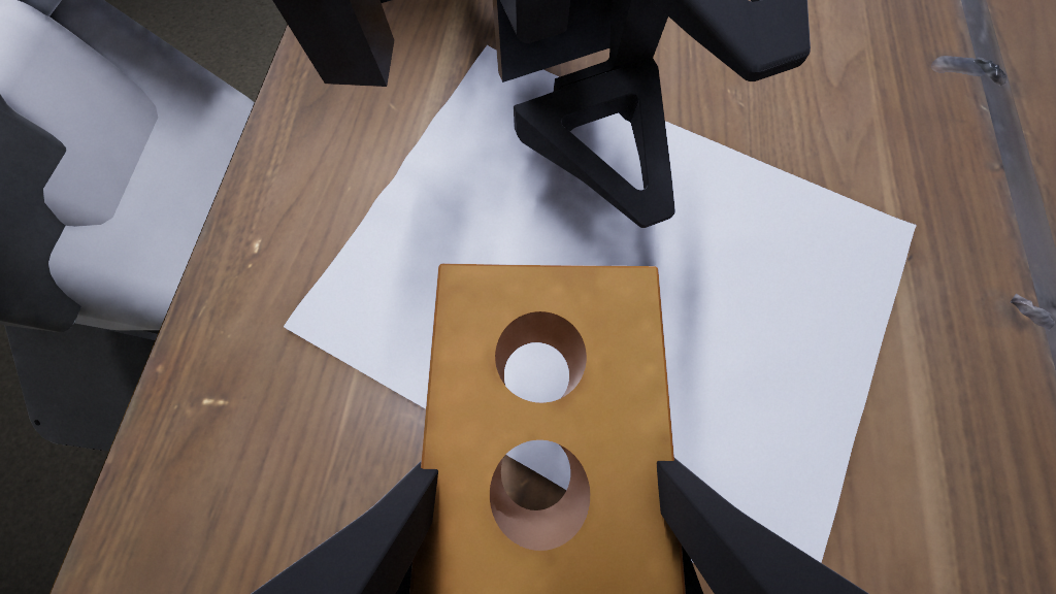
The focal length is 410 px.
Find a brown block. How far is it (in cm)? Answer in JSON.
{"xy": [585, 532], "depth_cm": 8.1}
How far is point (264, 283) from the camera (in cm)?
22.5
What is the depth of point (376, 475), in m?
0.20
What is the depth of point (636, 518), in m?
0.08
